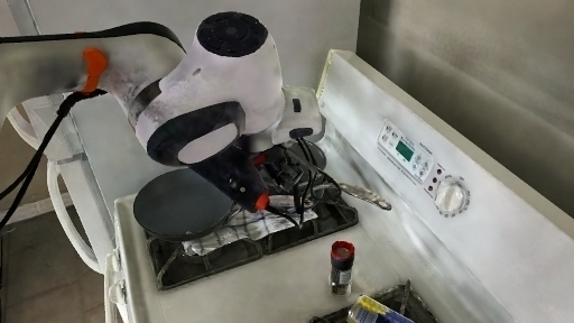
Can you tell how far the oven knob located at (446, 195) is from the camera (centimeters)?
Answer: 68.4 cm
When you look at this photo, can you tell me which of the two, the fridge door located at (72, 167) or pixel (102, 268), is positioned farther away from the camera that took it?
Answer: pixel (102, 268)
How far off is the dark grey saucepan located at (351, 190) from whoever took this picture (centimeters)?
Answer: 80.9 cm
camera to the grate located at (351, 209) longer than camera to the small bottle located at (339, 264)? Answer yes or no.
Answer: yes
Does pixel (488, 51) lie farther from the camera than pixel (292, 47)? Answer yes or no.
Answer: no
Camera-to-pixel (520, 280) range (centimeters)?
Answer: 60.2 cm
